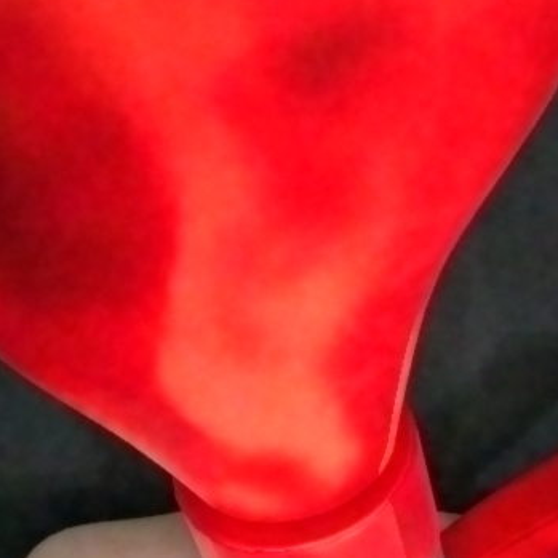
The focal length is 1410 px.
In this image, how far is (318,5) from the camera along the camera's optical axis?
0.117 metres

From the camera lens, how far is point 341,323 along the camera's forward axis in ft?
0.467

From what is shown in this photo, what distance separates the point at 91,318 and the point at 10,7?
0.116ft

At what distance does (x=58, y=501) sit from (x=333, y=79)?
0.349 ft

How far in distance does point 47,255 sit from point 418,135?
0.036m

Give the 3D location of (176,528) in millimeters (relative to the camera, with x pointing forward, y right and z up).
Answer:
(196, -14, -35)

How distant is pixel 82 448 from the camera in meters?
0.201

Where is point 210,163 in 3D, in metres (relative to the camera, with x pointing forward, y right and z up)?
(0.126, -0.006, 0.010)

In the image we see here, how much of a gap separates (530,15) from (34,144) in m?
0.044

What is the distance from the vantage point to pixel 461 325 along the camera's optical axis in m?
0.189

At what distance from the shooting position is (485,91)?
0.127 m

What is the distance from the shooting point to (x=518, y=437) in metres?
0.205

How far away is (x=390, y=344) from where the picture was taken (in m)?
0.151

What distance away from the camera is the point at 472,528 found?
0.193 m

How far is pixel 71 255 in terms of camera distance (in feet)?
0.435

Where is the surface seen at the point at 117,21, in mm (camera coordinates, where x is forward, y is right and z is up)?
(116, -13, 21)
